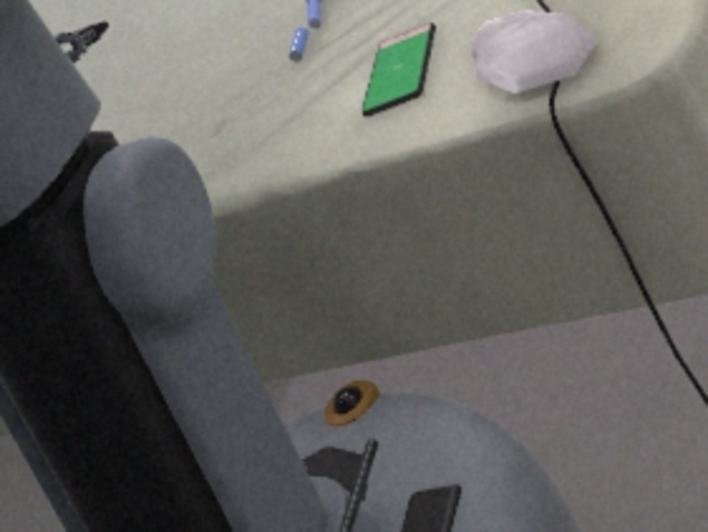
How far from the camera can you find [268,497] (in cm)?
115.6

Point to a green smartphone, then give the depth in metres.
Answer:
[389,84], 1.378 metres

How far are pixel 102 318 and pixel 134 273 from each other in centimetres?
6.7

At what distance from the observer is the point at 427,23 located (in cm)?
144.4

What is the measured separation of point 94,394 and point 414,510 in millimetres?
362

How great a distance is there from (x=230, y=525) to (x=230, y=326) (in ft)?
0.60

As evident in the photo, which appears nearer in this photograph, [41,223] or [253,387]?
[41,223]

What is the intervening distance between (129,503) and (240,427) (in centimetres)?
11.3

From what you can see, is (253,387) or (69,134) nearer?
(69,134)

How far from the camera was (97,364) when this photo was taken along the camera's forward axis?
42.90 inches

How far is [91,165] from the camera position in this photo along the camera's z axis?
110.1 cm

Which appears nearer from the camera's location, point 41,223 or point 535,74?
point 41,223

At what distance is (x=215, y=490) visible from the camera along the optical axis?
3.688ft

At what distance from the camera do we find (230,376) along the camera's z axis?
1148 millimetres

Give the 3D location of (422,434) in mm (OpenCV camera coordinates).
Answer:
(80, 189, 1353)

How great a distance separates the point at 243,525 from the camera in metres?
1.13

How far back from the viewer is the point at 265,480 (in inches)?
45.61

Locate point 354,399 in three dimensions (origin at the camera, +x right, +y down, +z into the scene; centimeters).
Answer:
(0.5, 15.8, 144.7)
